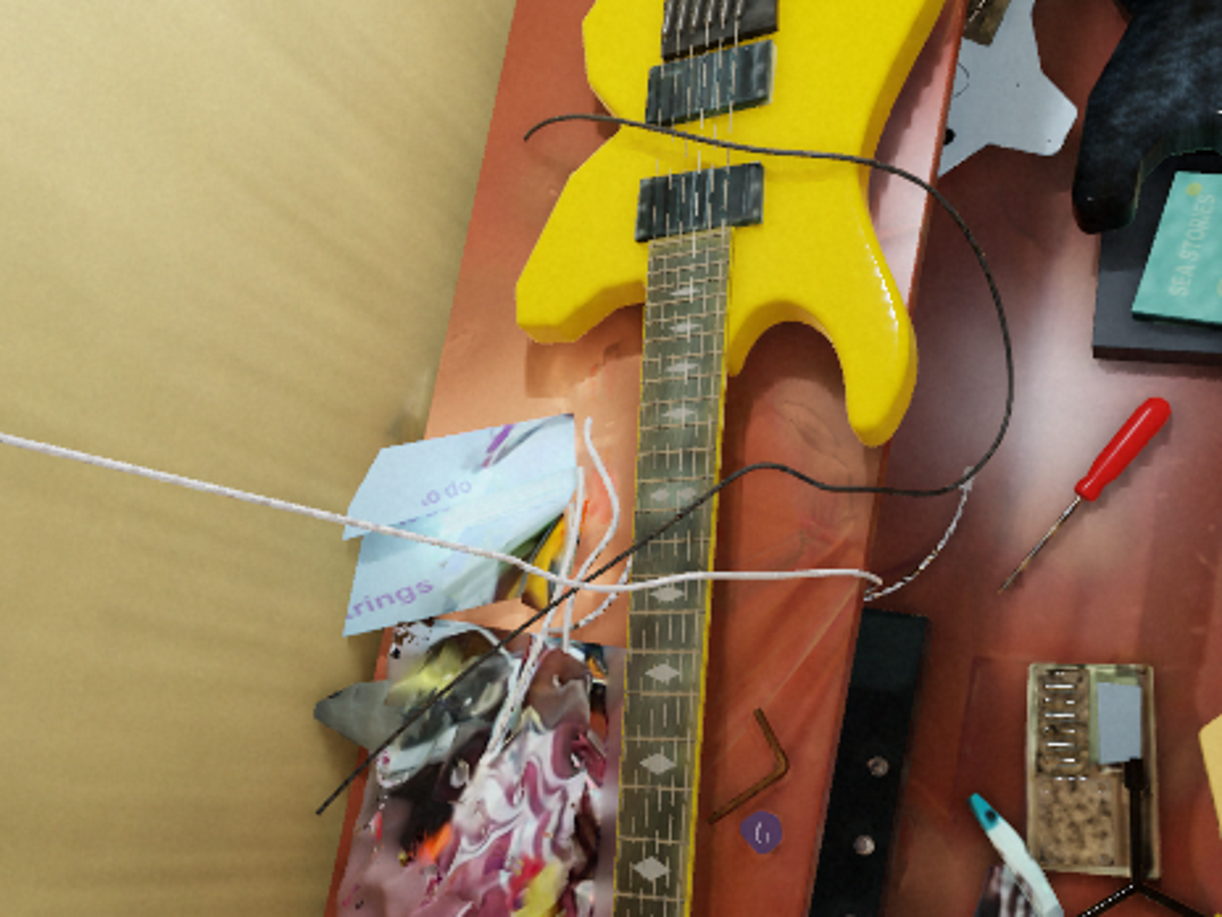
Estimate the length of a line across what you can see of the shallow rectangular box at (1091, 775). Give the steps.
True size ~ 15.7 cm
Endpoints: (1091, 664), (1091, 874)
Size in the image = 874 - 664 = 210 px
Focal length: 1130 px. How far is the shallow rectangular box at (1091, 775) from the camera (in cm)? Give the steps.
Depth = focal length * true size / size in the image = 1130 * 15.7 / 210 = 84.5 cm
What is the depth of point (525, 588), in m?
0.784
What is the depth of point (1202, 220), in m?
0.846
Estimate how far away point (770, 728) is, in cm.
69.6
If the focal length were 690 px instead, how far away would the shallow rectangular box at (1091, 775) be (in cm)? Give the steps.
Depth = focal length * true size / size in the image = 690 * 15.7 / 210 = 51.6 cm
